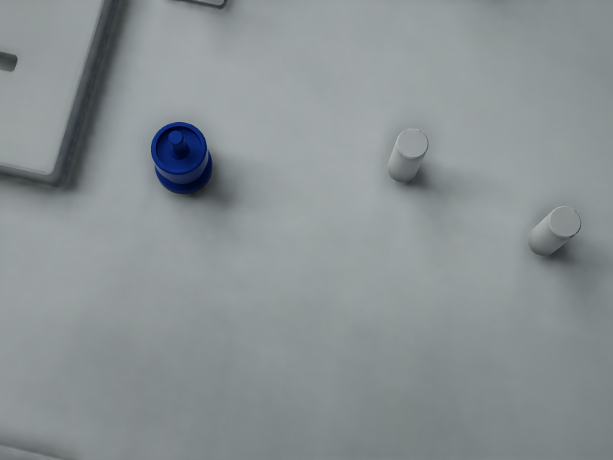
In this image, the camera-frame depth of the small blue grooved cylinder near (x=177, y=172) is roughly 223 mm.
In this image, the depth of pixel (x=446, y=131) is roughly 244 mm.
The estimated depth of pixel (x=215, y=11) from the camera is 250 mm.
